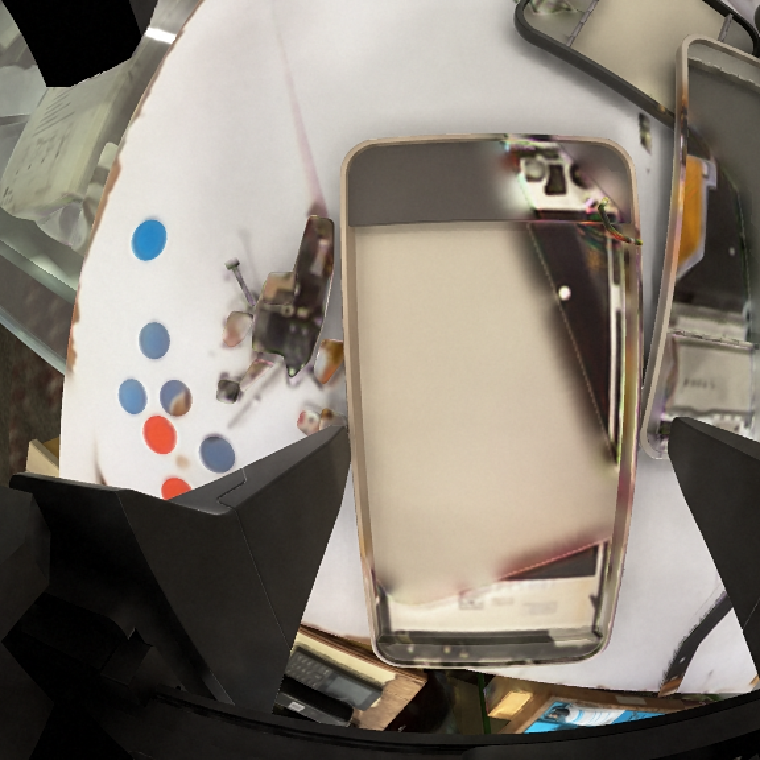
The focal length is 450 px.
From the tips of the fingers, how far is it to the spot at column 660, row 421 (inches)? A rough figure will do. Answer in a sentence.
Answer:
Measured at the fingertips, my distance to the spot at column 660, row 421 is 2 in.
